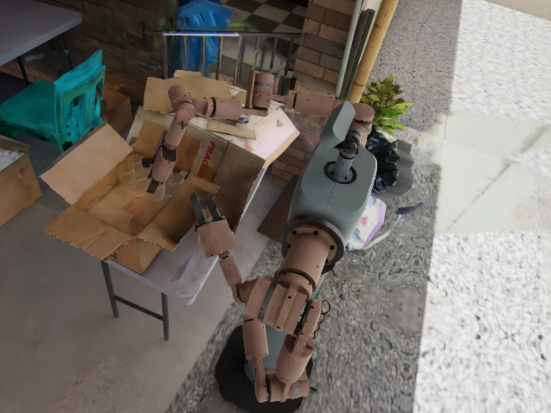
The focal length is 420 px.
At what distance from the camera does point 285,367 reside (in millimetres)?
1006

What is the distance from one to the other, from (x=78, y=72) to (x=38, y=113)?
46.4cm

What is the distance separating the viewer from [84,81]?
6.960 feet

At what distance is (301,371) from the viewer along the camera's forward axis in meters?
1.02

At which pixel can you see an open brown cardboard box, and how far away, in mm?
(92, 158), 1508 mm

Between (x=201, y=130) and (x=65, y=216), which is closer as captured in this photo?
(x=65, y=216)

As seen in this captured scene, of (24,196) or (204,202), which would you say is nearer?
(204,202)

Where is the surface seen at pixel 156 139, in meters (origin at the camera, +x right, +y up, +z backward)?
(-0.468, 0.263, -1.627)

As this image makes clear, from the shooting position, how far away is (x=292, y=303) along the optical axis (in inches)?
34.67

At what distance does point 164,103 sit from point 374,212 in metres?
1.43

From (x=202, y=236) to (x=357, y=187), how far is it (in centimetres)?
47.4

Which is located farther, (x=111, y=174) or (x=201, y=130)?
(x=201, y=130)

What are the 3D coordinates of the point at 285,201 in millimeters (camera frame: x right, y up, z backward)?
(63, 32, -2746)

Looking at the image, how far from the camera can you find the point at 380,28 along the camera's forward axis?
2090mm

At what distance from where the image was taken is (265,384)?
1.11 metres

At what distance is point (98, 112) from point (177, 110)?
153.8 cm

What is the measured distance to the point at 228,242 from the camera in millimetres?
1293

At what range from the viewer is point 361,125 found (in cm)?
137.3
